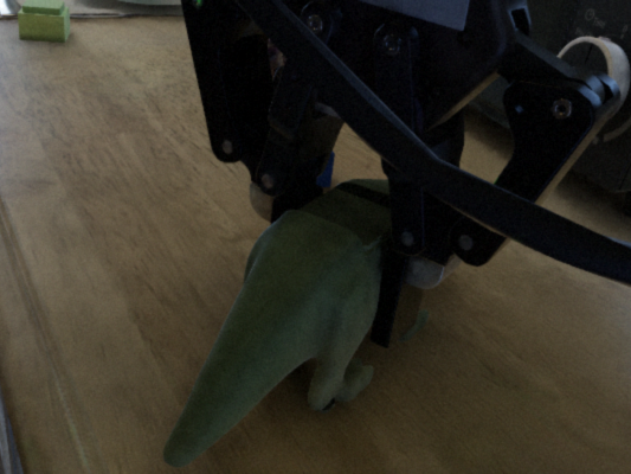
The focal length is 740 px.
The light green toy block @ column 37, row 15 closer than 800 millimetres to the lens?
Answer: yes
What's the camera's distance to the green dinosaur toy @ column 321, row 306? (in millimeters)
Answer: ~217 millimetres
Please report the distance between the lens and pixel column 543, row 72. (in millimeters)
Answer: ~190 millimetres
